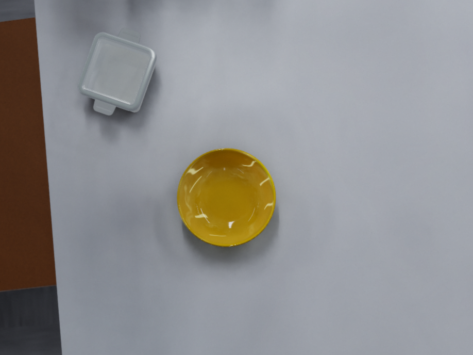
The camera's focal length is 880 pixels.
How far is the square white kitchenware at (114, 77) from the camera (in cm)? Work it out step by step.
Real size: about 13.7 cm
Opposite edges: (102, 113), (131, 30)
Apparent size = sqrt((131 - 102)^2 + (113 - 30)^2) = 88 px
Distance from the camera = focal length * real size / apparent size = 880 * 13.7 / 88 = 137.0 cm
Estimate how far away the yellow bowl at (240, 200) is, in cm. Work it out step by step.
Real size: about 15.0 cm
Opposite edges: (191, 232), (261, 162)
Apparent size = sqrt((261 - 191)^2 + (232 - 162)^2) = 99 px
Distance from the camera = focal length * real size / apparent size = 880 * 15.0 / 99 = 133.3 cm
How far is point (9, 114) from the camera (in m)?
1.886
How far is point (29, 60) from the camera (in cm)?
189.1
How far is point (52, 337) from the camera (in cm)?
215.6
